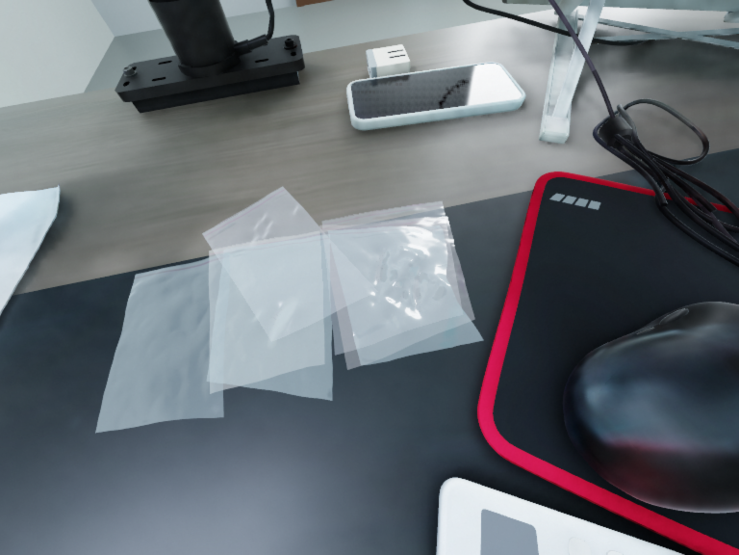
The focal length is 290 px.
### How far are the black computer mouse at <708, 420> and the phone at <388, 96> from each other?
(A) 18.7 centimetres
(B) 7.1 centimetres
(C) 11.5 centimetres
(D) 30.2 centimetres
(D)

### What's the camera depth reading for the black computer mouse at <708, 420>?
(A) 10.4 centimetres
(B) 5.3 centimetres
(A)

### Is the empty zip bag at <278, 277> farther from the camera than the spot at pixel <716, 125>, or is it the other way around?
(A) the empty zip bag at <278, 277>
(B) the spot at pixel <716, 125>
(B)

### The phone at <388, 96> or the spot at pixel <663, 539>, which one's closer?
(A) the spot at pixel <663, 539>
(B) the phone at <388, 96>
(A)

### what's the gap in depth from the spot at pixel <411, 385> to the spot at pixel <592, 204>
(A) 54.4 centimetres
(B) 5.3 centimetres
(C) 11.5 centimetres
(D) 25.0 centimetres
(B)

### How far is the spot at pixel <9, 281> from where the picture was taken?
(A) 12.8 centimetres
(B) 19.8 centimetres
(B)

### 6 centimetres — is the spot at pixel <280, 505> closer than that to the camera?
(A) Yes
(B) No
(B)

